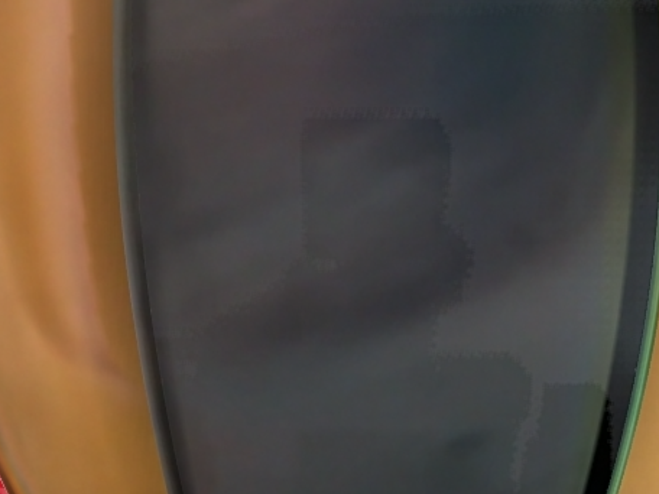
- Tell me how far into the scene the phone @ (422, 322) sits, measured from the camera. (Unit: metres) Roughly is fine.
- 0.07 metres
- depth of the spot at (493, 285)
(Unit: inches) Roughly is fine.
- 3 inches
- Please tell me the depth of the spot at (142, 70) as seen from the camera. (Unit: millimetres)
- 62 millimetres
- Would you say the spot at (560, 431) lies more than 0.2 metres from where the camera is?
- no
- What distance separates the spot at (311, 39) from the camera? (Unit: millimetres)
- 60 millimetres
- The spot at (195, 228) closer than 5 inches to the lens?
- yes
